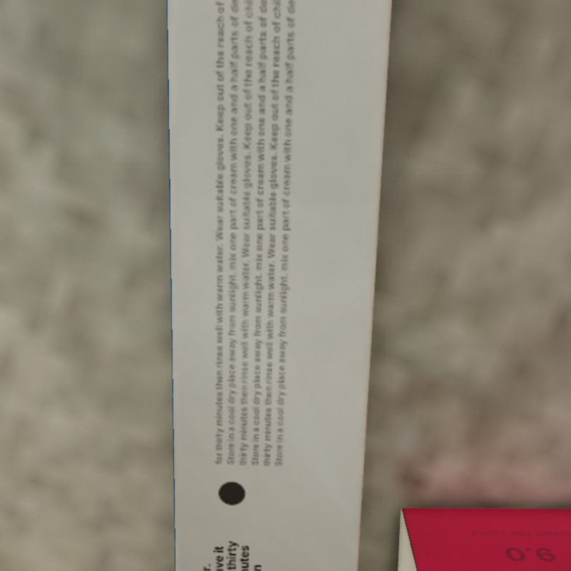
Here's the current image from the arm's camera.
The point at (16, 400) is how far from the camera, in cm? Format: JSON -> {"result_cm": 17.8}
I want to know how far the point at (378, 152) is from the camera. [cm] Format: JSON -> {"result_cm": 12.0}
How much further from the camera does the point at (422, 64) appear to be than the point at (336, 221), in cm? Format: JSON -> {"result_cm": 3.7}
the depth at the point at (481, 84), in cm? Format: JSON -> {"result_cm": 16.1}
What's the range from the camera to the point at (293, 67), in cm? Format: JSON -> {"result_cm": 11.6}
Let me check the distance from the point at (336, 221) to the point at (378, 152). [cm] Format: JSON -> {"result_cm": 1.1}
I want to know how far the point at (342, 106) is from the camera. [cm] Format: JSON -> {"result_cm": 11.8}
